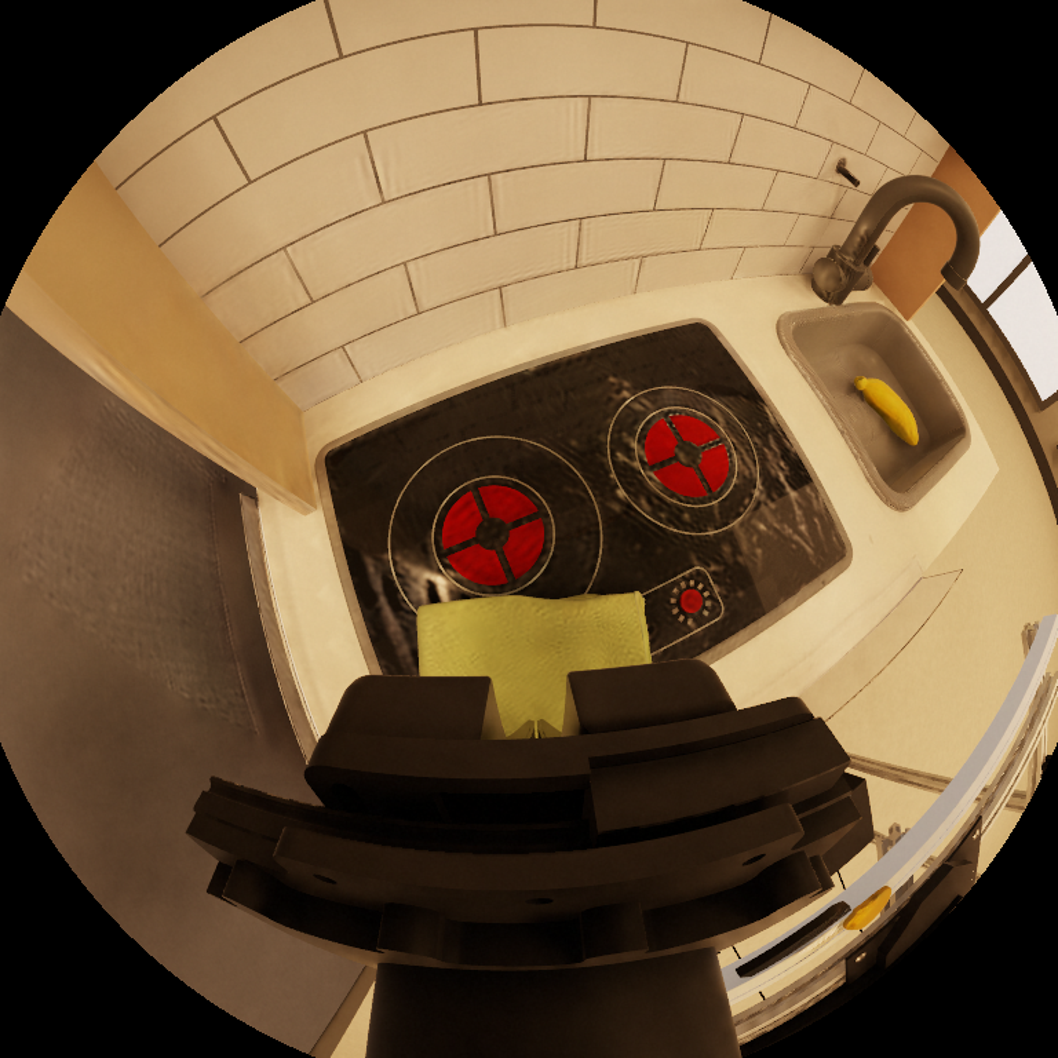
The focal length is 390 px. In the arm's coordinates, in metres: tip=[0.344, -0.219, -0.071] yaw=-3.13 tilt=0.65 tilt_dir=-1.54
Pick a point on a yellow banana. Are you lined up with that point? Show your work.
Yellow banana: at (879, 393)
Spot straight below the gripper: (536, 722)
Error right in the image ≈ 0.375 m
Error up in the image ≈ 0.230 m
Image right, in the arm's axes = (cos(yaw), sin(yaw)) = (cos(-3.13), sin(-3.13)) = (-1.000, -0.012)
Image up, in the arm's axes = (-sin(yaw), cos(yaw)) = (0.012, -1.000)
Move = error right * image right + error up * image up = 0.375 * (-1.000, -0.012) + 0.230 * (0.012, -1.000) = (-0.372, -0.235) m
New position = tip + move = (0.344, -0.219) + (-0.372, -0.235) = (-0.028, -0.454) m
Length of the move = sqrt((-0.372)^2 + (-0.235)^2) = 0.440 m
Lined up (within 0.02 m)? 0.440 >= 0.02, so no
